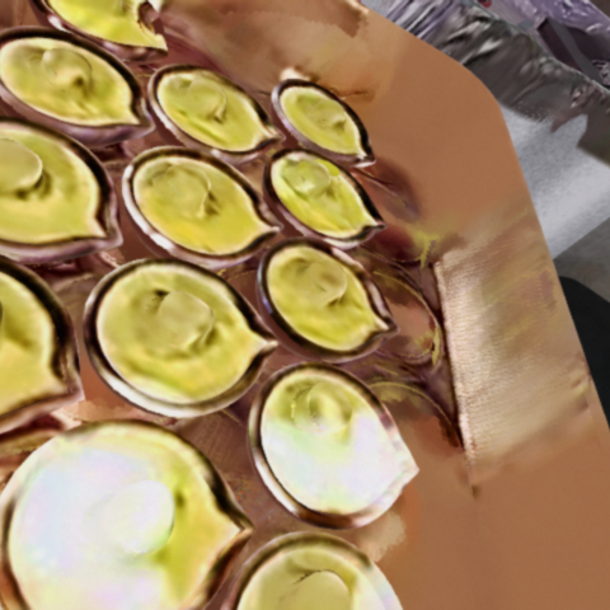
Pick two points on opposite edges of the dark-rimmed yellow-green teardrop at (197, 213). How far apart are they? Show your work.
Real size ~ 6.9 cm
Opposite edges: (138, 155), (245, 261)
Size in pixels = sqrt((245 - 138)**2 + (261 - 155)**2) = 151 px
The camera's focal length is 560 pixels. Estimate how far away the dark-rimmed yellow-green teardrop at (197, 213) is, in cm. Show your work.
Distance from the camera = focal length * real size / size in pixels = 560 * 6.9 / 151 = 25.6 cm
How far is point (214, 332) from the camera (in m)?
0.227
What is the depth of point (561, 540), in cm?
24.1
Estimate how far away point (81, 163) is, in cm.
23.9
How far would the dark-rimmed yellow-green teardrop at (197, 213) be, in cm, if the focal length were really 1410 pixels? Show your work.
Distance from the camera = focal length * real size / size in pixels = 1410 * 6.9 / 151 = 64.4 cm
